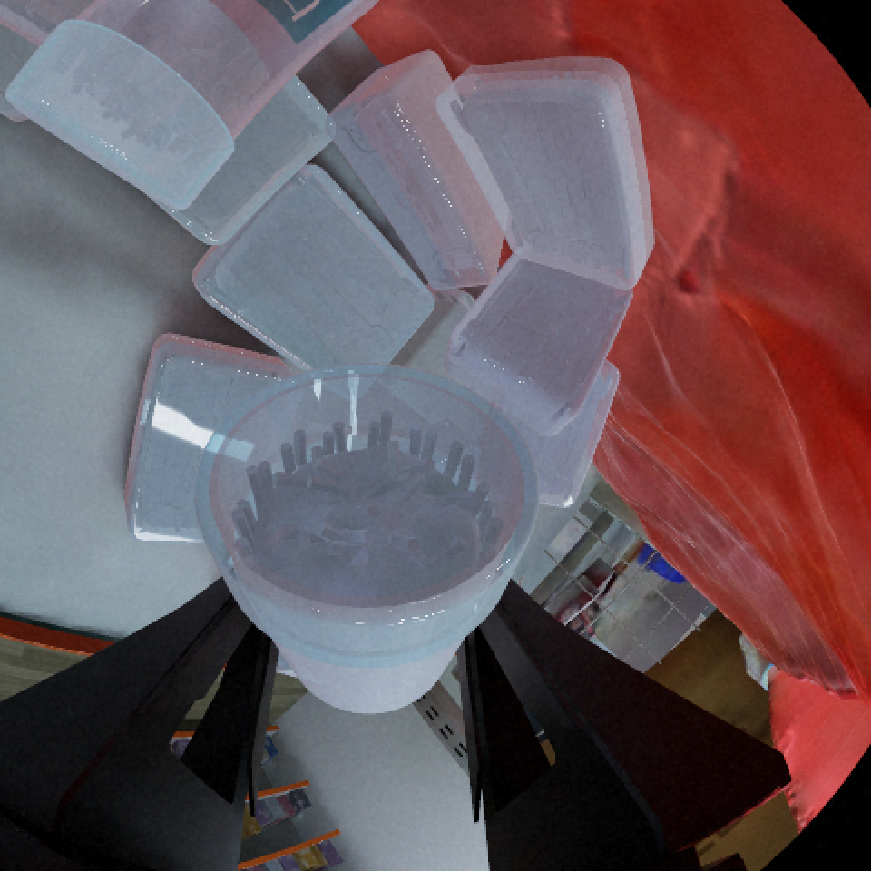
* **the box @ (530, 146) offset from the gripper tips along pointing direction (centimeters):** 4.9
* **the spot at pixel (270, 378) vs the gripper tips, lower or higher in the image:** higher
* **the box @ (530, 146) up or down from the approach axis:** up
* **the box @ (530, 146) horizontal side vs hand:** right
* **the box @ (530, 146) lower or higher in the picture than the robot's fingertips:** higher
